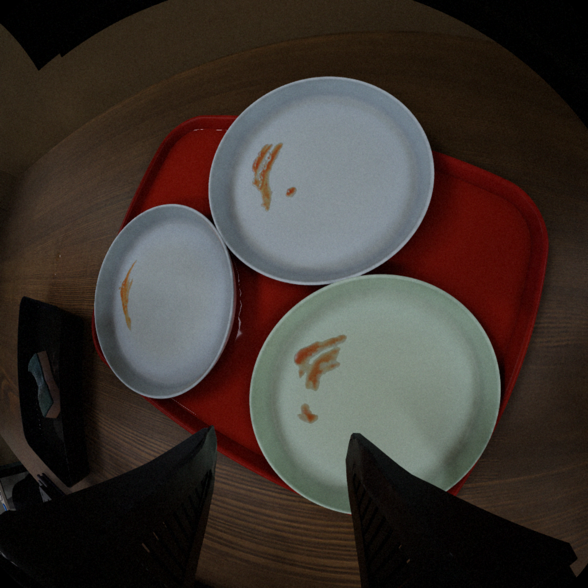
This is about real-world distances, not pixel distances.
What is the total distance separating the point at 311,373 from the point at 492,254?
0.561ft

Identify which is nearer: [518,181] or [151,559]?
[151,559]

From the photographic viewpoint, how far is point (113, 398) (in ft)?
0.868

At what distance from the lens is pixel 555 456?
13.8 centimetres

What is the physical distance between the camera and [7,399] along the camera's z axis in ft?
1.260

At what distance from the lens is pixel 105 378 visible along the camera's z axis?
0.271 meters

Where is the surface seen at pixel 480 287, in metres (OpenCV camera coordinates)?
(0.142, -0.005, 0.177)

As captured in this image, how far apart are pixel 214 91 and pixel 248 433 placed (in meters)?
0.393

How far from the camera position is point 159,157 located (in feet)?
0.880

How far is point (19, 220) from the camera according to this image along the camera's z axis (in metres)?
0.434

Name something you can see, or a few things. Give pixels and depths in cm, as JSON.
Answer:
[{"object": "white plate", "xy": [187, 296], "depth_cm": 24.0}, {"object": "black tray", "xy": [46, 318], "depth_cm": 31.6}]

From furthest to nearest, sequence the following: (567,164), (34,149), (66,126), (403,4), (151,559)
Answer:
(34,149) → (66,126) → (403,4) → (567,164) → (151,559)

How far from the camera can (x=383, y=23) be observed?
22.0 centimetres

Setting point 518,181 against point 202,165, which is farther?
point 202,165

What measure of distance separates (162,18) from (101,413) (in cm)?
52.9

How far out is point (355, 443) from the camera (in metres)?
0.077

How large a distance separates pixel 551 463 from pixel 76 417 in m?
0.543

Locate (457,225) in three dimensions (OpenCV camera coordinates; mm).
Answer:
(129, -54, 186)
